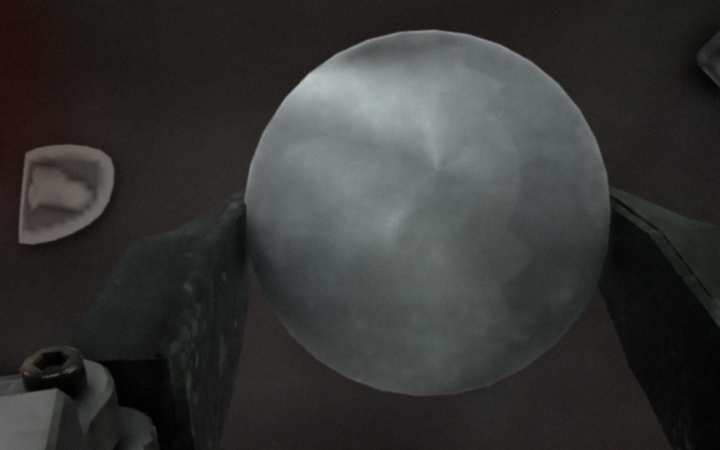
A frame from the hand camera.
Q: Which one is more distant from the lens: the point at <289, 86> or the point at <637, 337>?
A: the point at <289, 86>
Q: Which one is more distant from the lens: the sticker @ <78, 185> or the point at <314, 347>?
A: the sticker @ <78, 185>
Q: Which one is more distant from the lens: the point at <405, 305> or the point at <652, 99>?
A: the point at <652, 99>
